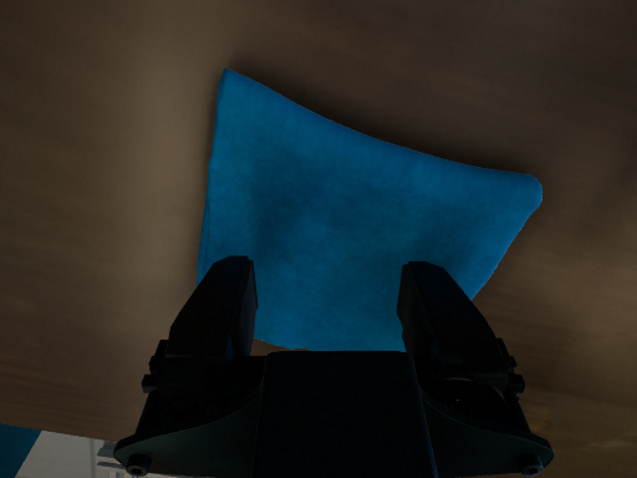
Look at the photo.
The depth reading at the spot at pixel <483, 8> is 132 mm.
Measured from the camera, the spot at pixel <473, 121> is 151 mm away.
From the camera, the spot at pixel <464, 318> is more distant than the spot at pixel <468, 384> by 21 mm.
